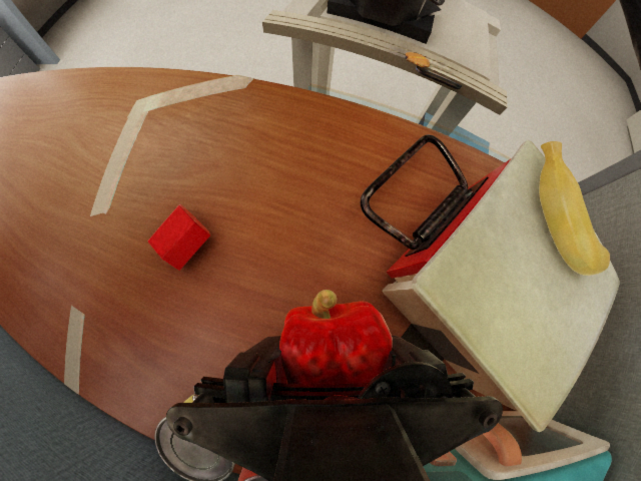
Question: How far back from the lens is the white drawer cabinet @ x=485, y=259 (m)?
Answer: 0.143

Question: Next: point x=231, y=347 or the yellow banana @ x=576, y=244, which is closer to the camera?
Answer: yellow banana @ x=576, y=244

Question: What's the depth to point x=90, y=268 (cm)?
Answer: 23.0

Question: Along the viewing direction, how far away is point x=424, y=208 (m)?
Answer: 0.257

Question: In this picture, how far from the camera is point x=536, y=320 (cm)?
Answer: 13.7

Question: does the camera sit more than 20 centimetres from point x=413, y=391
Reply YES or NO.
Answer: NO

